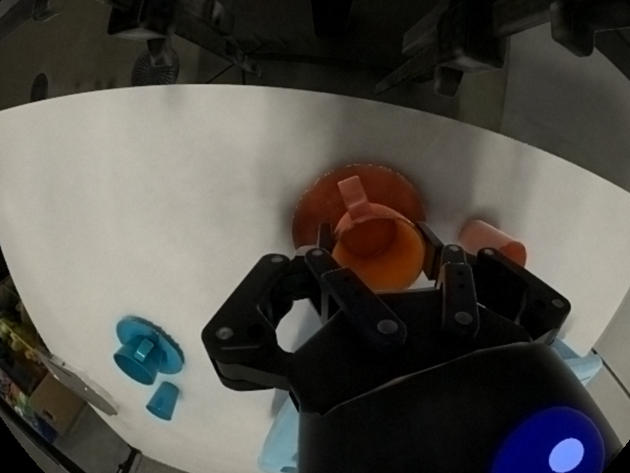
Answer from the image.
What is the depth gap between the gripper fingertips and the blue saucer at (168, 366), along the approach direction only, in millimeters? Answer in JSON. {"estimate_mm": 20}
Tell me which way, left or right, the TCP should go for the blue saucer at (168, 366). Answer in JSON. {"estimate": "left"}
